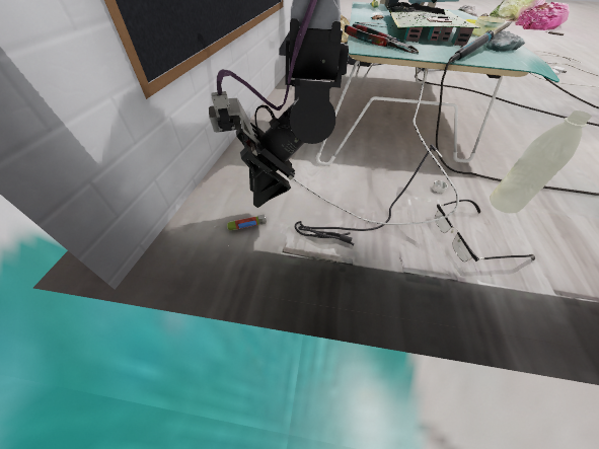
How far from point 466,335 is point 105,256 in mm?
579

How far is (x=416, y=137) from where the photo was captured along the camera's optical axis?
77.0 centimetres

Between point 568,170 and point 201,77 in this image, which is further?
point 568,170

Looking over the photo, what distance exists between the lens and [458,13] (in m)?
0.845

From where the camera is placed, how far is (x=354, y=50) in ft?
1.806

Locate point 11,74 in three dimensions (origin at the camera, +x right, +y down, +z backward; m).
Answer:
(-0.284, -0.148, -0.248)

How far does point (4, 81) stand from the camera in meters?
0.244

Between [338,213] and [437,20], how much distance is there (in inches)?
21.44

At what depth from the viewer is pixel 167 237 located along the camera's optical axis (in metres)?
0.508

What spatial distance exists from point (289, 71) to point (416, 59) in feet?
1.151

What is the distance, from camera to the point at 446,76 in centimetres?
111.1

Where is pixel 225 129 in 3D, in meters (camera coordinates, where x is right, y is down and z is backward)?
(-0.104, -0.134, -0.350)

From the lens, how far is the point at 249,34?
704mm

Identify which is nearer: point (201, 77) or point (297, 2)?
point (297, 2)

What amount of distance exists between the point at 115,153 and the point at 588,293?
81.8cm

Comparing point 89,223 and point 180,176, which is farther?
point 180,176

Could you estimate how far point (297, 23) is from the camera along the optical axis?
30.3cm
